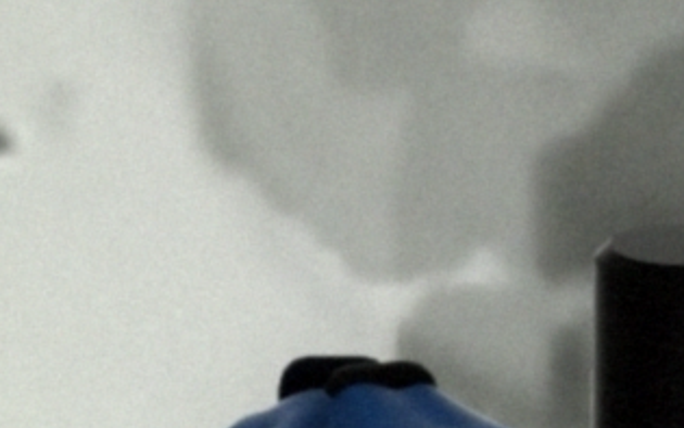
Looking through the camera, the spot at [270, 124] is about 17.1 cm away.
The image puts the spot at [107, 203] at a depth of 17.5 cm.
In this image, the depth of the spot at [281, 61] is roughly 16.8 cm.
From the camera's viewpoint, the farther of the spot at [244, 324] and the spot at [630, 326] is the spot at [244, 324].
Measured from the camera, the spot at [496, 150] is 17.0 cm away.
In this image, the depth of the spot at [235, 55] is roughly 16.8 cm.
